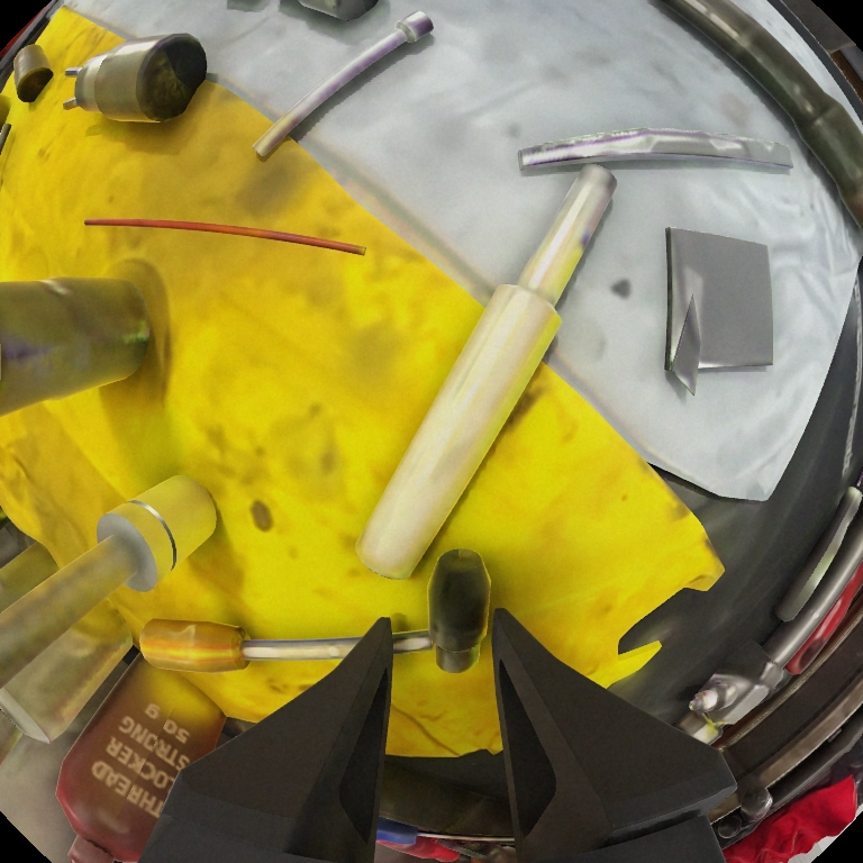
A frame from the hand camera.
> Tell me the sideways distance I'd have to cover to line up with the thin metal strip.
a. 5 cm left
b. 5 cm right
b
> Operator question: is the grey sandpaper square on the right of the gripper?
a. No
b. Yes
b
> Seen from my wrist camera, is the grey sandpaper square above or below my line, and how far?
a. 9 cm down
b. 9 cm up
b
